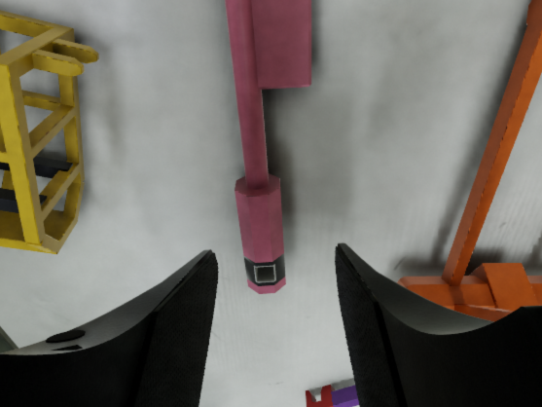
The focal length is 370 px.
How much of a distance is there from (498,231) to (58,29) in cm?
22.2

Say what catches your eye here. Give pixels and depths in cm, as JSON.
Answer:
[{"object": "stay", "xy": [344, 400], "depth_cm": 27.8}, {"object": "cage", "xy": [6, 227], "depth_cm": 15.9}, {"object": "brake shaft", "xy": [279, 60], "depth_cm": 13.5}]

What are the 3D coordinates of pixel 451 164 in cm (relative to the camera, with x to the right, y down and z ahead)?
(8.6, -1.9, 17.4)

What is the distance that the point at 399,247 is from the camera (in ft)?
0.677

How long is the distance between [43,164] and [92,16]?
6.2cm

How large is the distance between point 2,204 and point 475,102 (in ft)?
0.621

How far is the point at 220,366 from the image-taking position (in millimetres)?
276

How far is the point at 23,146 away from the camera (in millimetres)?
118

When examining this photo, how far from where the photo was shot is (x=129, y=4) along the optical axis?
0.441 feet

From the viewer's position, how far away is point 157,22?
138 mm

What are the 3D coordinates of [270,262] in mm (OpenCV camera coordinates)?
(0, 28, 180)

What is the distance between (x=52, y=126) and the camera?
0.136 meters

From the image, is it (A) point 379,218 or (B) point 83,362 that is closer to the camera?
(B) point 83,362

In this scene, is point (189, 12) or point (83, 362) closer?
point (83, 362)

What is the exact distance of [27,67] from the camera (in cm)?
11.3

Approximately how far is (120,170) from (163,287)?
88mm

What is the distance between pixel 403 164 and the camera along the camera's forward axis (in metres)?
0.174

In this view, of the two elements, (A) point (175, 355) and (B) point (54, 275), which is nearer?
(A) point (175, 355)
